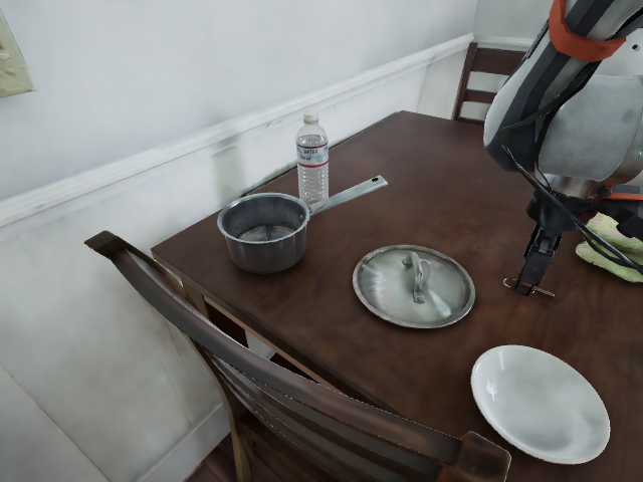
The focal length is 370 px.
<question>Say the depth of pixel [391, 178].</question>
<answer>Approx. 89.3 cm</answer>
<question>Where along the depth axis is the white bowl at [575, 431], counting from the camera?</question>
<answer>Approx. 39.6 cm</answer>
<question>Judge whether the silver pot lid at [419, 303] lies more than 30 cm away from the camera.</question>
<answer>Yes</answer>
